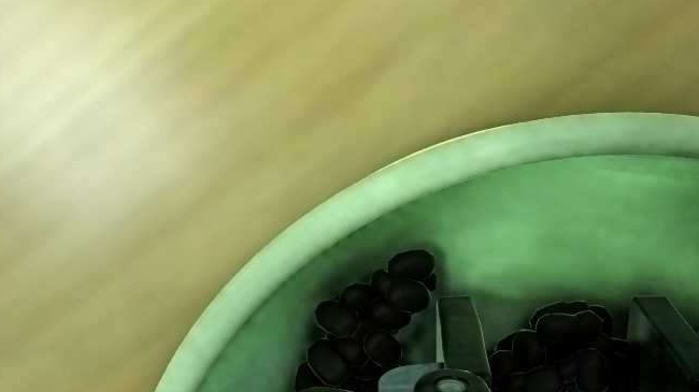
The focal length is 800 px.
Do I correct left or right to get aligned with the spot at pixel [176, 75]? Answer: Left
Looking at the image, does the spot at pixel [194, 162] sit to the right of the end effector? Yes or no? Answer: No
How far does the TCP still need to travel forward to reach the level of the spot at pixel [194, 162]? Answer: Approx. 7 millimetres
